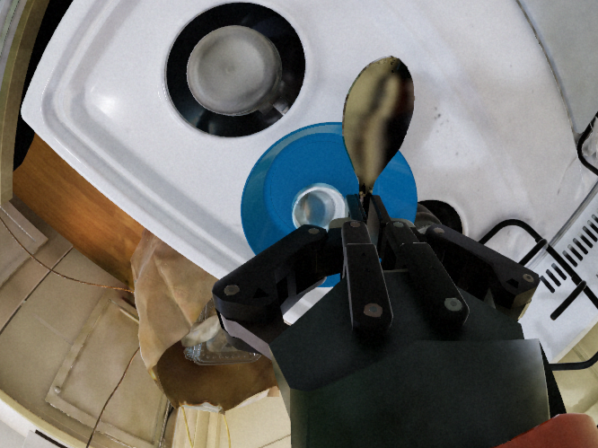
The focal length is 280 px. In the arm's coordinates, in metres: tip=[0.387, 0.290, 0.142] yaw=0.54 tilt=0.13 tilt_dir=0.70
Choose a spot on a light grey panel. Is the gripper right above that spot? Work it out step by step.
Light grey panel: at (563, 24)
Where the gripper would land: (343, 181)
Error right in the picture ~ 0.201 m
Error up in the picture ~ 0.170 m
Picture right, in the arm's axes = (cos(yaw), sin(yaw)) = (cos(0.54), sin(0.54)) = (0.858, 0.514)
Picture up, in the arm's axes = (-sin(yaw), cos(yaw)) = (-0.514, 0.858)
Move = error right * picture right + error up * picture up = 0.201 * (0.858, 0.514) + 0.170 * (-0.514, 0.858) = (0.085, 0.249) m
Goal = tip + move = (0.387, 0.290) + (0.085, 0.249) = (0.472, 0.539) m
Length of the move = sqrt(0.085**2 + 0.249**2) = 0.263 m
Lined up (within 0.02 m)? 0.263 >= 0.02, so no
